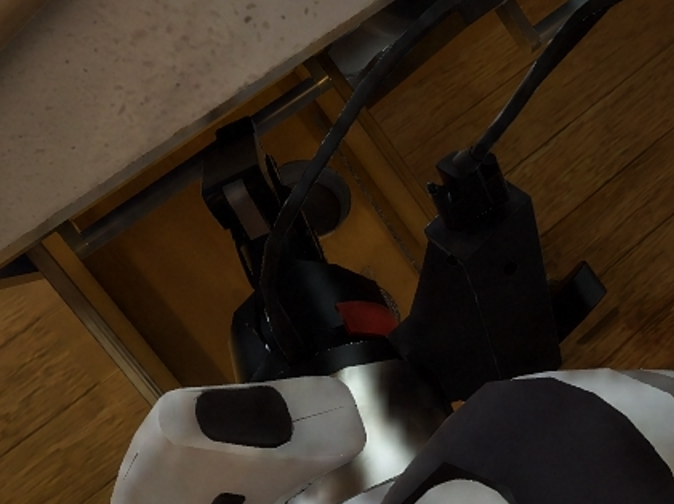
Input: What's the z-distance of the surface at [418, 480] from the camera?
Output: 18.0 cm
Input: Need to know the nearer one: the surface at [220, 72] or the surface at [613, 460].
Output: The surface at [613, 460]
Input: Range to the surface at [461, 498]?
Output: 16.9 cm
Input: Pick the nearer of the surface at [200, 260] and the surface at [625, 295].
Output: The surface at [200, 260]
